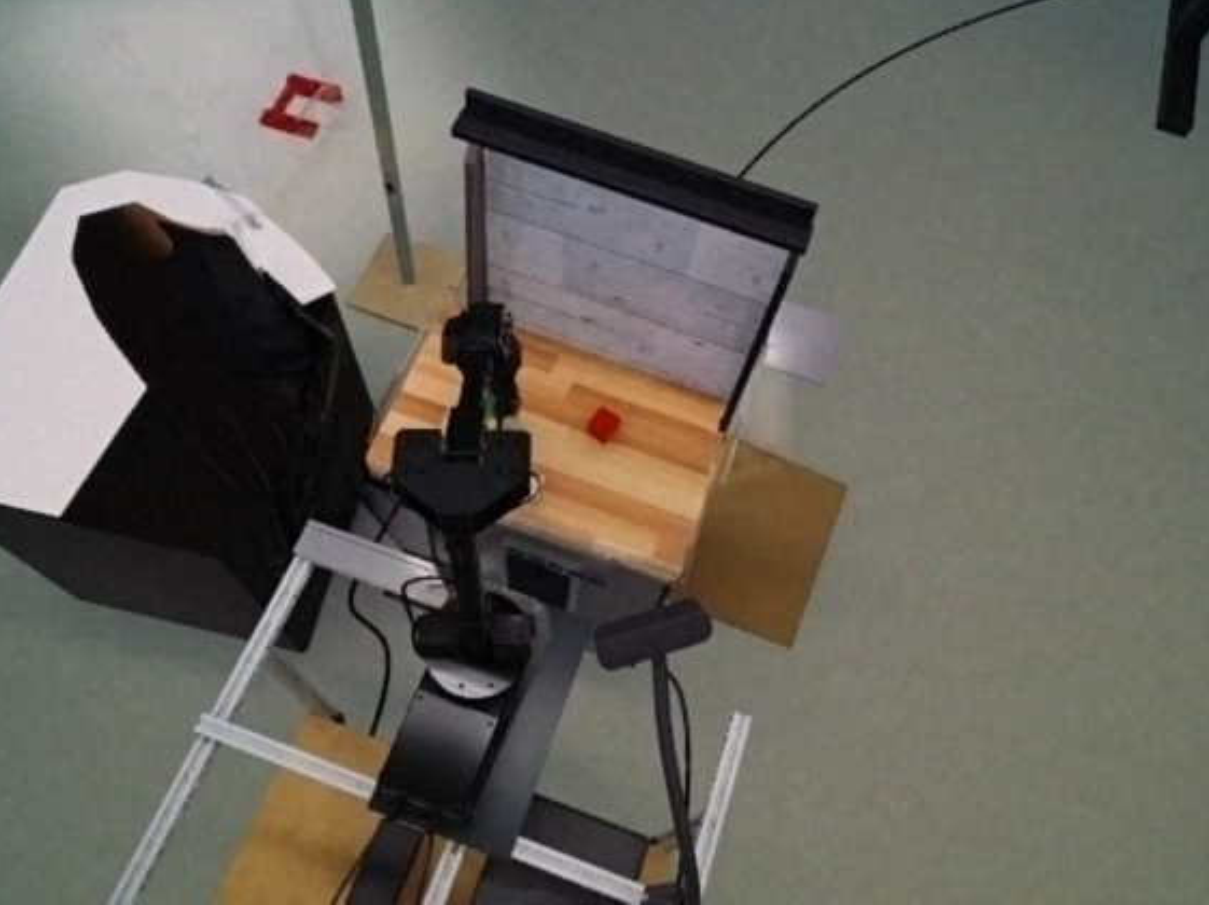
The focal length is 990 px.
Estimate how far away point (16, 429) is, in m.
1.192
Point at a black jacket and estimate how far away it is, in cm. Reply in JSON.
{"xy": [268, 429], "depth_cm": 118.4}
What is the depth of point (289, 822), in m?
1.310
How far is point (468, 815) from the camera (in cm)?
95.8
